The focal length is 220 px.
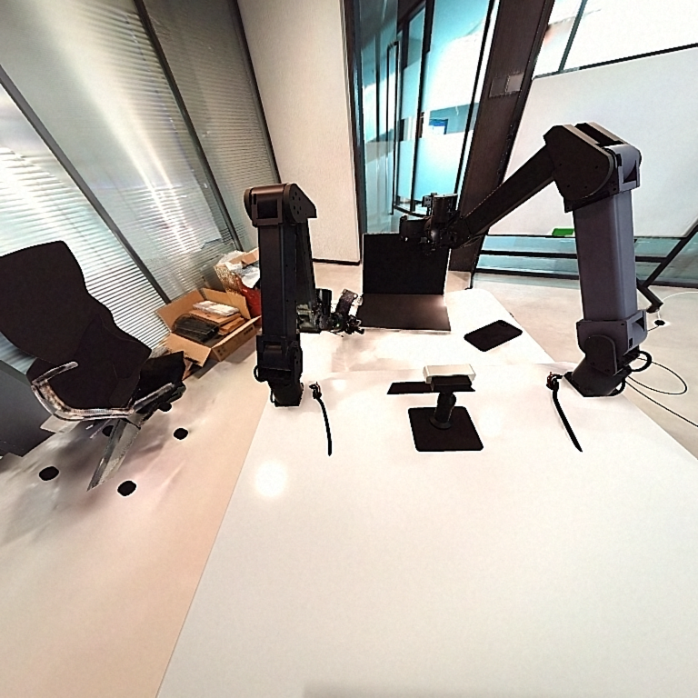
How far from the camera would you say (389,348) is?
0.68 metres

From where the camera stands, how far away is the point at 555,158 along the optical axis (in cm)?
33.6

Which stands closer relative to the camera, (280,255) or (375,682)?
(375,682)

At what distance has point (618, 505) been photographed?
292 mm

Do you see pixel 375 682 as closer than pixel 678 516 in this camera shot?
Yes

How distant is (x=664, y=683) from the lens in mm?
196

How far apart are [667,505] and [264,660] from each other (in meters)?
0.52

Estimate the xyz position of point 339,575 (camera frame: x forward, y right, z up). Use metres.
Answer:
(0.266, -0.012, -0.275)

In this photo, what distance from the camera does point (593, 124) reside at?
0.34 metres

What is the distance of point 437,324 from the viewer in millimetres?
718

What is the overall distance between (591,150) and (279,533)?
68.1 centimetres

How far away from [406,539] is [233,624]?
0.711 feet

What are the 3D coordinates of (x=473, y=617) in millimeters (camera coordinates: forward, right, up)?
(233, 132, -286)

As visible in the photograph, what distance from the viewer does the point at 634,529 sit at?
274 millimetres

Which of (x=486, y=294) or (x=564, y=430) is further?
(x=486, y=294)

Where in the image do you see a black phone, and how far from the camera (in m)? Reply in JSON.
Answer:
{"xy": [491, 333], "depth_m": 0.670}

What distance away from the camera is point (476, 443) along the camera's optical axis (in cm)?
36.5

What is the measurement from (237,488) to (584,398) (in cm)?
64.2
